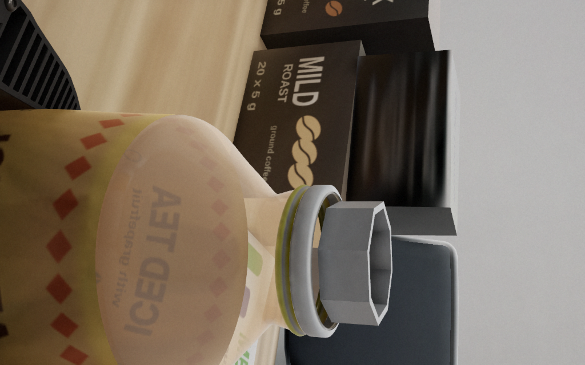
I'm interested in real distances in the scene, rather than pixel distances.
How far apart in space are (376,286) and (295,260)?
0.03 meters

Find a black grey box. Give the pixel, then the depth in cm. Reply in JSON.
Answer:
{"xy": [398, 171], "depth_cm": 42.8}

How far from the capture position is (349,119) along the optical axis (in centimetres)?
45.2

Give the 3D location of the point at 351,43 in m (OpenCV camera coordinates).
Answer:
(0.050, -0.118, 0.490)

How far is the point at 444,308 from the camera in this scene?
1.44 meters

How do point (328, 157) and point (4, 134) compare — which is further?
point (328, 157)

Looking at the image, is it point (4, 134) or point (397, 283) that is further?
point (397, 283)

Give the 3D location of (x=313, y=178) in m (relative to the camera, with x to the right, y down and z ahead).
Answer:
(0.016, -0.003, 0.436)

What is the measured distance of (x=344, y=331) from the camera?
4.665ft

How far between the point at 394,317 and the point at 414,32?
105.1cm

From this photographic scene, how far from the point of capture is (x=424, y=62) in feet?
1.49

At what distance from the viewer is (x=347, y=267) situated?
4.32 inches

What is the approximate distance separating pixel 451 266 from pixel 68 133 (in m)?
1.44

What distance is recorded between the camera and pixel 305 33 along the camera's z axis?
525 millimetres

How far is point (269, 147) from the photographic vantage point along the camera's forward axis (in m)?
0.46

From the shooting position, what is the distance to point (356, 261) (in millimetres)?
109

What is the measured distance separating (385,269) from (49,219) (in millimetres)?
71

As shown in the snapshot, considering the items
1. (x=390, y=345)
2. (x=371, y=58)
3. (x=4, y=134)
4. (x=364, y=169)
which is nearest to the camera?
(x=4, y=134)
